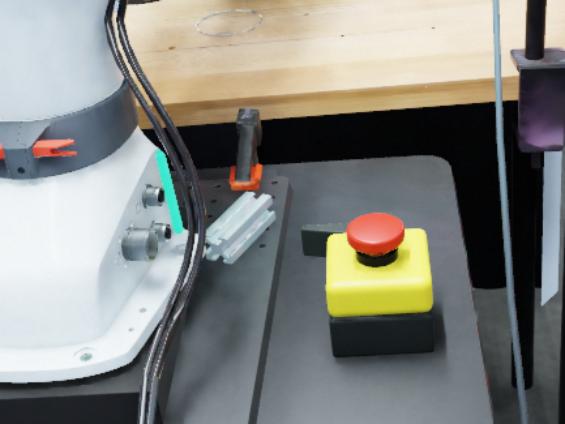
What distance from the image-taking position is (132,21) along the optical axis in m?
1.339

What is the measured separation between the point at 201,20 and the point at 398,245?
65.3 cm

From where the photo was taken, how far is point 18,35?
2.254ft

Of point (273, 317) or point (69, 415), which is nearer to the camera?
point (69, 415)

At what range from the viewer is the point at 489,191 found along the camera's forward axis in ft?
6.917

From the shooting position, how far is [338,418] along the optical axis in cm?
71.0

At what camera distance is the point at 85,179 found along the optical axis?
0.725 metres

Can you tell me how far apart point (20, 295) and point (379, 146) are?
4.712 ft

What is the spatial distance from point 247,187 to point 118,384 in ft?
0.953

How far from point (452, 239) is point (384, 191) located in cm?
10.0

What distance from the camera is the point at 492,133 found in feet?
6.703

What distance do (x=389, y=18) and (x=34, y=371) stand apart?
70.5cm

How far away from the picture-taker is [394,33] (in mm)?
1215

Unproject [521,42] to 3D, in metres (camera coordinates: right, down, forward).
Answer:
(0.254, -0.180, 1.155)

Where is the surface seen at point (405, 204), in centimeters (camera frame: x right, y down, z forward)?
(10.6, -0.7, 93.2)

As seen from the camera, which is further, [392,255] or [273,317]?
[273,317]

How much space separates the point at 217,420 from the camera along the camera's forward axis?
701mm

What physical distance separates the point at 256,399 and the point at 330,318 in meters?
0.076

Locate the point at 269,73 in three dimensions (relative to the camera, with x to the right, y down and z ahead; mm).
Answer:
(-14, -147, 1157)

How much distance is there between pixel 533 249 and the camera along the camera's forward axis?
180.5cm
